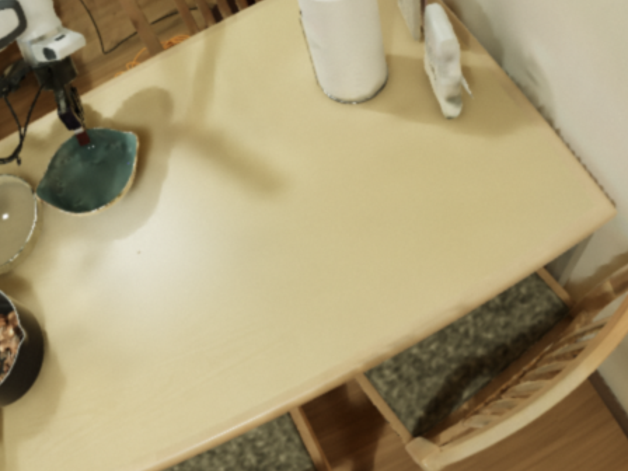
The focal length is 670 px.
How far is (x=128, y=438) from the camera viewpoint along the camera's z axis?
1.018 meters

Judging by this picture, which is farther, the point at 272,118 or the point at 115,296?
the point at 272,118

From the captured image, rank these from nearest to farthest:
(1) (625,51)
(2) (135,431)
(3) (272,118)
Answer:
(1) (625,51)
(2) (135,431)
(3) (272,118)

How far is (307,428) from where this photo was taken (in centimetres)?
132.2

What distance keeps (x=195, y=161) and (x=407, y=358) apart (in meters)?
0.571

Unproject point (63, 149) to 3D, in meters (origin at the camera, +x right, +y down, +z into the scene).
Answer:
(-0.469, -0.153, 1.190)

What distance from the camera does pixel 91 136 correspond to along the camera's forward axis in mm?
1200

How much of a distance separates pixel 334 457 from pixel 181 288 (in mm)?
821

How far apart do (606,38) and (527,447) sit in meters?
1.144

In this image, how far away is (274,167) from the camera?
45.82 inches

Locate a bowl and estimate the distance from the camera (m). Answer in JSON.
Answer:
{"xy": [114, 168], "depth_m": 1.176}

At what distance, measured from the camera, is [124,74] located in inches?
51.27

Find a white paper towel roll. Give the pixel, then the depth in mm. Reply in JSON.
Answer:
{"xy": [330, 32], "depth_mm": 1000}

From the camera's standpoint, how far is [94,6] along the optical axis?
8.099 ft

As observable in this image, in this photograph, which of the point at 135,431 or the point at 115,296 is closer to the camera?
the point at 135,431

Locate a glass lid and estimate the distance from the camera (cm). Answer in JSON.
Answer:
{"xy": [4, 212], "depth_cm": 116.1}

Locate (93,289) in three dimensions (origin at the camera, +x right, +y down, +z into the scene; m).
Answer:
(-0.382, 0.102, 1.128)

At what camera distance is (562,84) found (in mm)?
1023

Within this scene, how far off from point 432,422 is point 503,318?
0.829ft

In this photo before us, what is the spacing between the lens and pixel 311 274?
1079 mm
